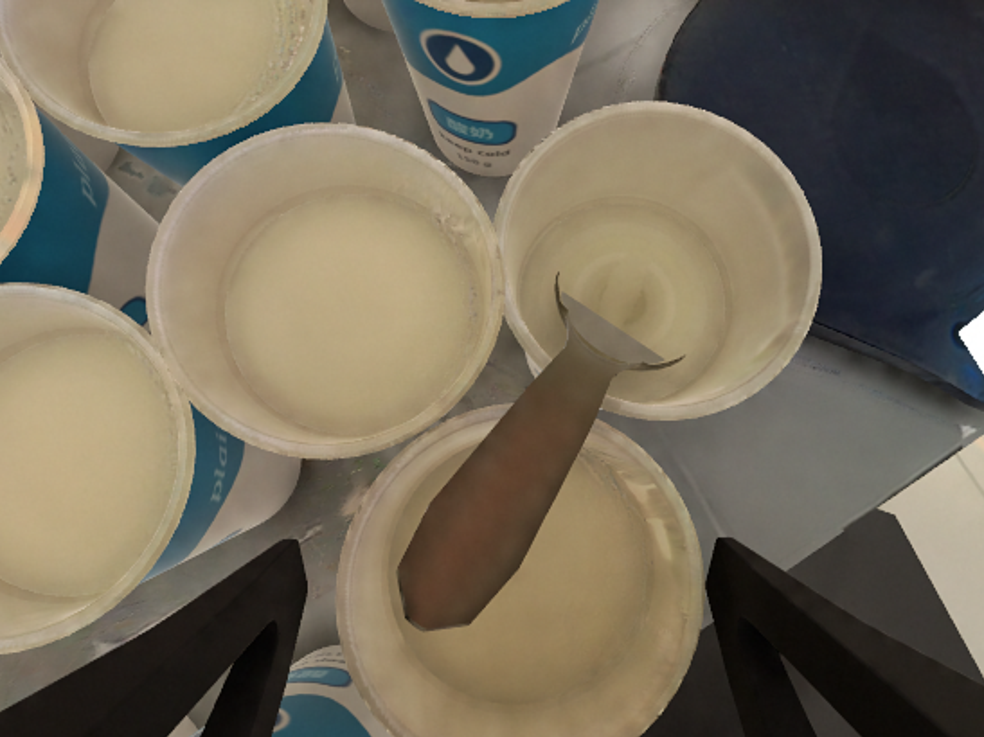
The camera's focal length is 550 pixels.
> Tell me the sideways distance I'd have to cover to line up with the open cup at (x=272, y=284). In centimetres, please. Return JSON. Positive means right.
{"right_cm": -5.6}
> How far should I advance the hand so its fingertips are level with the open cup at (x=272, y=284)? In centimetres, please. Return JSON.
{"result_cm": 4.8}
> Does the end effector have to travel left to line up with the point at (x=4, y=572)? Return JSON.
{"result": true}
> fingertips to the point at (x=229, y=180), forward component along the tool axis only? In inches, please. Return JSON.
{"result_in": 1.7}
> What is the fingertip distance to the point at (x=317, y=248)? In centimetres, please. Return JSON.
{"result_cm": 8.7}
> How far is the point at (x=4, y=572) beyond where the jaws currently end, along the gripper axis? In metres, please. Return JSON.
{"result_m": 0.010}
